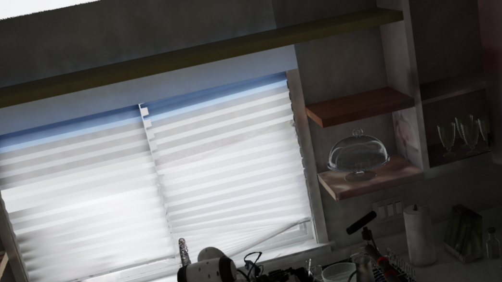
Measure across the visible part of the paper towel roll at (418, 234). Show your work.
Physical span ≈ 12.7 cm
Opposite edges: (406, 236), (432, 233)
Apparent span = √((432 − 406)² + (236 − 233)²) = 26 px
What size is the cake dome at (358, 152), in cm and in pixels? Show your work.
Physical span ≈ 23.3 cm
Opposite edges: (337, 168), (377, 139)
Apparent span = √((377 − 337)² + (168 − 139)²) = 49 px
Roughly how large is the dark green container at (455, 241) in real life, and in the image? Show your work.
Physical span ≈ 30.6 cm
Opposite edges: (461, 204), (463, 263)
Apparent span = √((463 − 461)² + (263 − 204)²) = 59 px
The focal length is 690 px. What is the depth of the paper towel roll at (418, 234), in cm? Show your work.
Depth = focal length × physical span / apparent span = 690 × 12.7 / 26 = 337.0 cm
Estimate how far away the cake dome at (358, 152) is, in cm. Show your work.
Depth = focal length × physical span / apparent span = 690 × 23.3 / 49 = 328.1 cm
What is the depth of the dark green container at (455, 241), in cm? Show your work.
Depth = focal length × physical span / apparent span = 690 × 30.6 / 59 = 357.9 cm
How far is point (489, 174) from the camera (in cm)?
360.9
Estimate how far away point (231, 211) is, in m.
3.36
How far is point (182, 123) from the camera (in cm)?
319.9
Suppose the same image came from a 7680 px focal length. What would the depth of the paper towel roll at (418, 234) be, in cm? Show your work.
Depth = focal length × physical span / apparent span = 7680 × 12.7 / 26 = 3751.4 cm
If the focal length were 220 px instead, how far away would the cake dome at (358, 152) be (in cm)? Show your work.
Depth = focal length × physical span / apparent span = 220 × 23.3 / 49 = 104.6 cm
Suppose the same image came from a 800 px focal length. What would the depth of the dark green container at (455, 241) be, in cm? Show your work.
Depth = focal length × physical span / apparent span = 800 × 30.6 / 59 = 414.9 cm
